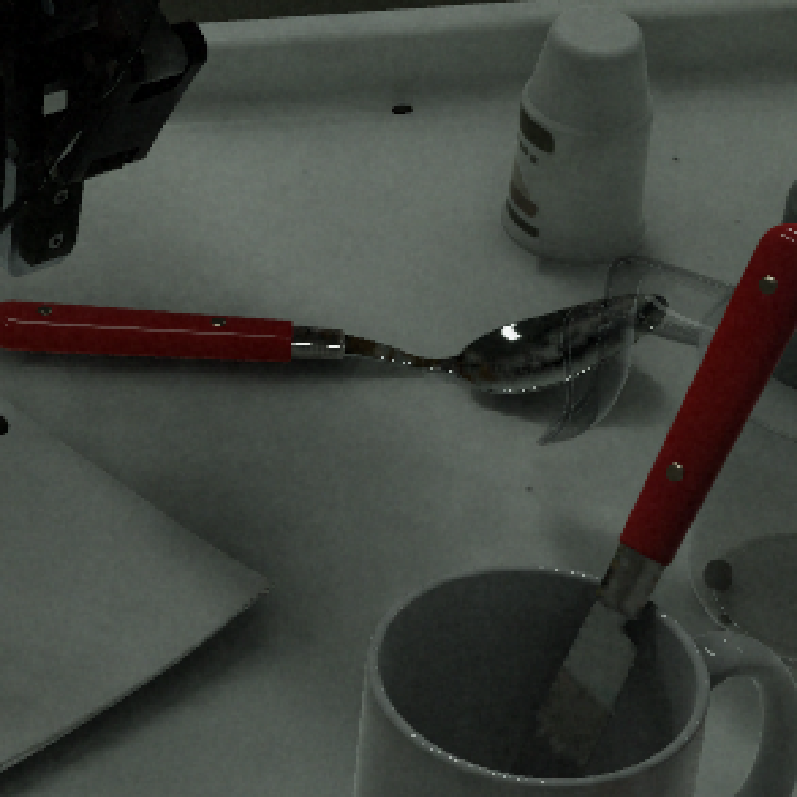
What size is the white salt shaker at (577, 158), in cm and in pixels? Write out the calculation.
Actual span ≈ 7.6 cm
Endpoints: (570, 263), (588, 5)
Span in the image = √((588 - 570)² + (263 - 5)²) = 259 px
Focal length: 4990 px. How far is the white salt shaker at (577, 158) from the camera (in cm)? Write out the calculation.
Depth = focal length × actual span / span in the image = 4990 × 7.6 / 259 = 146.4 cm
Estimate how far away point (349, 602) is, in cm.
133.4
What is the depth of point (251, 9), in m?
2.911
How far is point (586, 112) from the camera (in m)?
1.436
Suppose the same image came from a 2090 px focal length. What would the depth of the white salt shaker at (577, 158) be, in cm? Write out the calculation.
Depth = focal length × actual span / span in the image = 2090 × 7.6 / 259 = 61.3 cm
